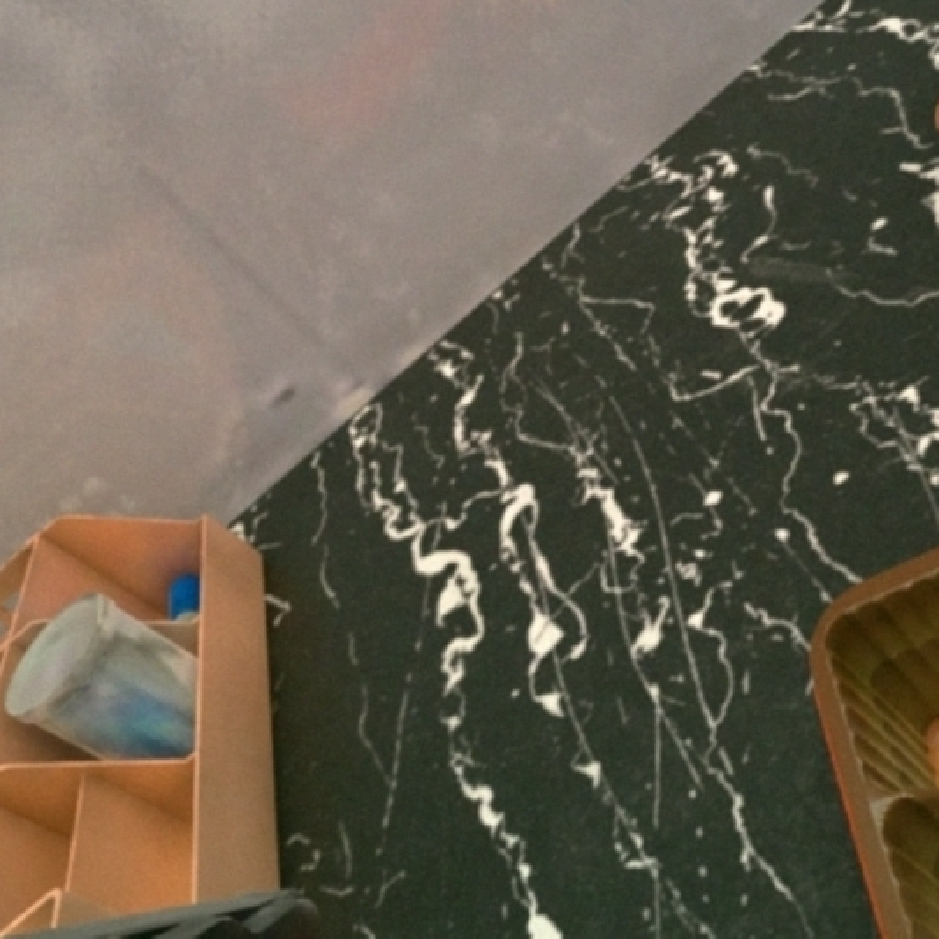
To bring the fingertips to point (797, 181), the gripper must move 4.3 inches right, 0.0 inches up and 16.0 inches forward.
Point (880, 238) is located 14.2 inches from the end effector's fingertips.
